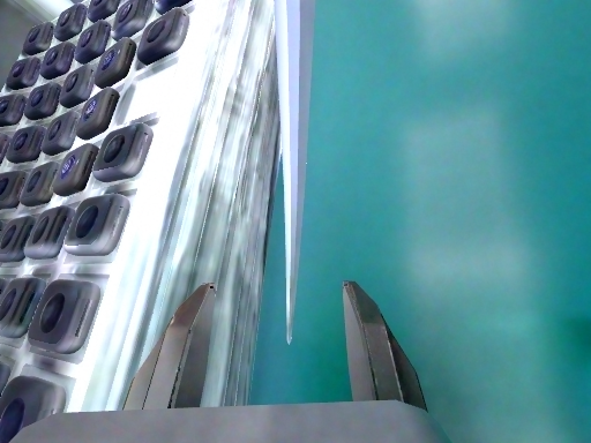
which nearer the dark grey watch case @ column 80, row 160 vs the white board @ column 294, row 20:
The white board
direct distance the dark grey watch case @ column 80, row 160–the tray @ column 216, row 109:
4.5 inches
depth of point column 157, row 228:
8.4 inches
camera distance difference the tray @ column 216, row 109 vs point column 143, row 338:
2.4 inches
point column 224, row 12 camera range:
10.8 inches
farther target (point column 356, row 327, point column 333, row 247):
Point column 333, row 247
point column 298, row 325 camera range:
9.8 inches
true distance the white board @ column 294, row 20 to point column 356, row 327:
4.1 inches
